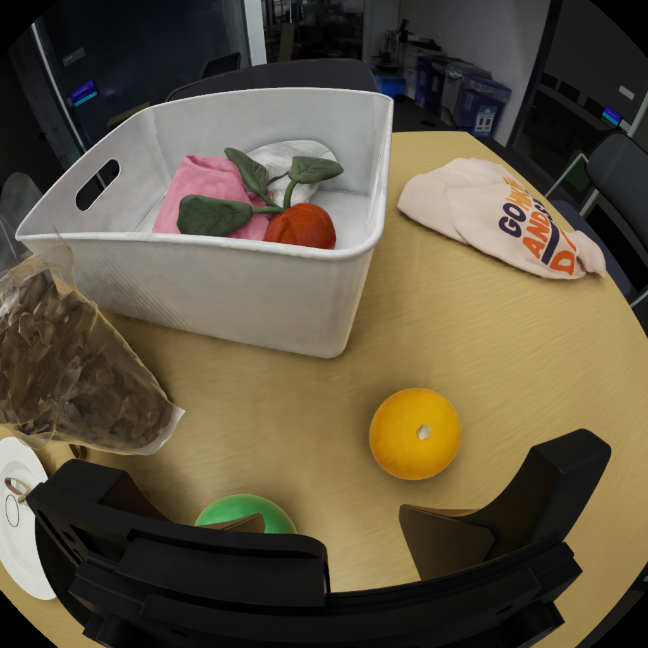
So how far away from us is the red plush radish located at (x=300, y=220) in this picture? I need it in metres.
0.27

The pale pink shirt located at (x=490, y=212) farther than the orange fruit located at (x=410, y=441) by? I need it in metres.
0.14

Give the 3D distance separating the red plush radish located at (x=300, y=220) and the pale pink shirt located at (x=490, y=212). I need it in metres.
0.27

